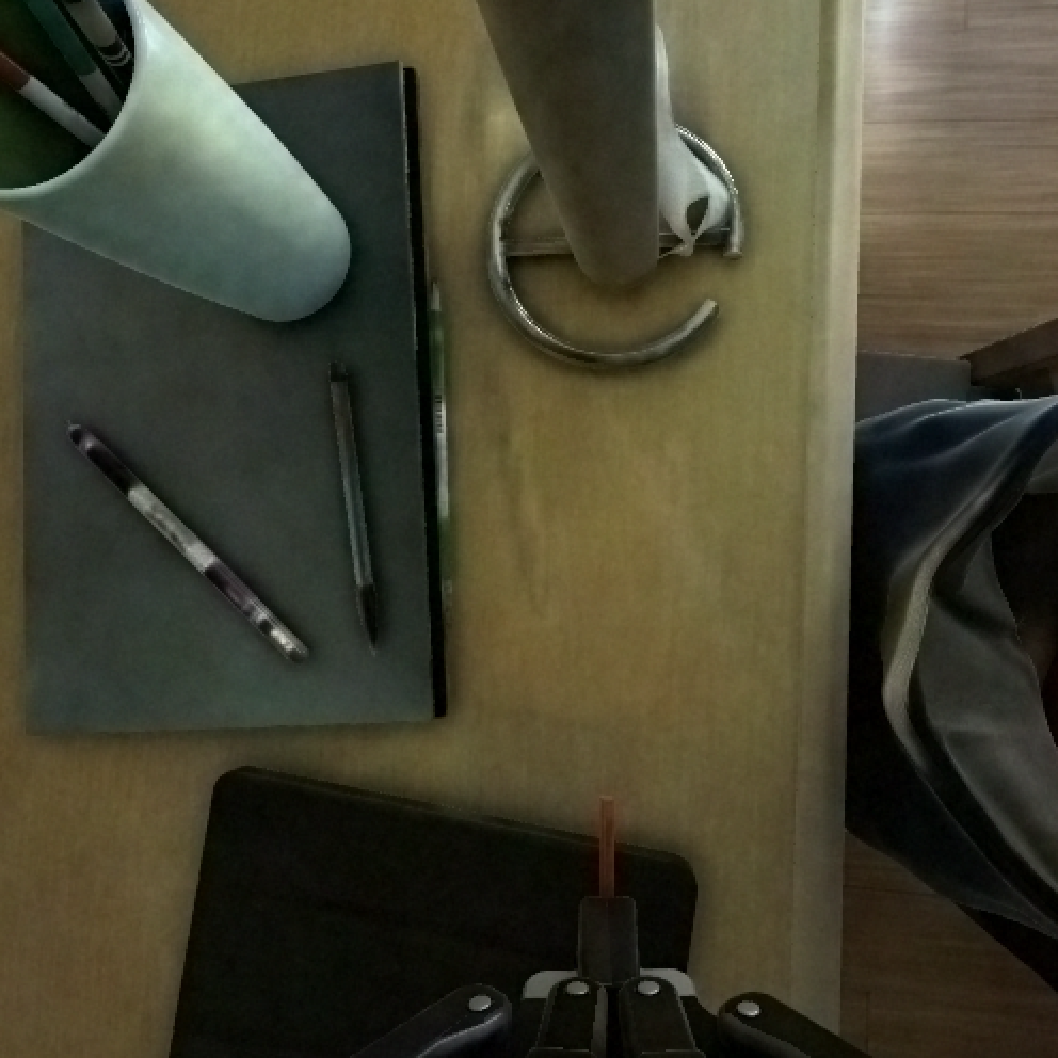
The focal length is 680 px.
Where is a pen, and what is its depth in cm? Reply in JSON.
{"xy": [370, 602], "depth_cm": 33.5}
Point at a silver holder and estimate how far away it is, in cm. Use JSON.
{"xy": [513, 306], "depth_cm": 35.4}
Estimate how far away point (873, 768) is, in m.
0.405
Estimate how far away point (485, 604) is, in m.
0.356
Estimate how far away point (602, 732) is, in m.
0.345
